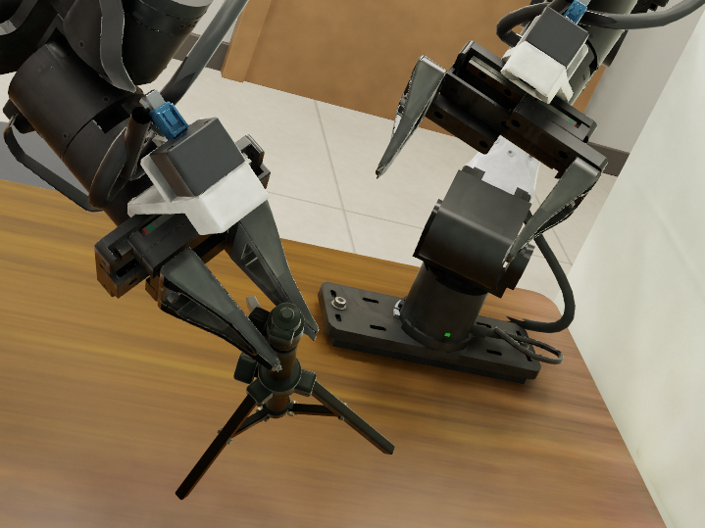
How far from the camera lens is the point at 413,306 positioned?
1.059 metres

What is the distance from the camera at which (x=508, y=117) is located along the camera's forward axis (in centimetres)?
80.9

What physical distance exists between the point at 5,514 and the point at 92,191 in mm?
264

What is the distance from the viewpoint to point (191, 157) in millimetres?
554

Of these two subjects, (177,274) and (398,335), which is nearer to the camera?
(177,274)

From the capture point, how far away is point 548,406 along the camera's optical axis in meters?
1.083

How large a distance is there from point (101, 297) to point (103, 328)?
0.040 meters

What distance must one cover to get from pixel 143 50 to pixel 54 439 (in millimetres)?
325

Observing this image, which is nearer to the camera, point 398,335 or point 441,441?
point 441,441

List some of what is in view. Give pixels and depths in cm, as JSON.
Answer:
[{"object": "black mini tripod", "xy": [285, 329], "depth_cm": 62.6}]

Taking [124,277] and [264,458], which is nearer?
[124,277]

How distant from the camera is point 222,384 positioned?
0.949 m

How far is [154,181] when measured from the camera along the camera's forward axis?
580mm

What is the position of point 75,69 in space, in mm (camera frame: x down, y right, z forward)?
(-101, -144, 648)

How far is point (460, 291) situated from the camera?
1.035m

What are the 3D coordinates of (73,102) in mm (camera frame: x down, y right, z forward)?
(-84, -144, 644)

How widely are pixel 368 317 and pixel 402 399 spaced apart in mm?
84

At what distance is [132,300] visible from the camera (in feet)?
3.276
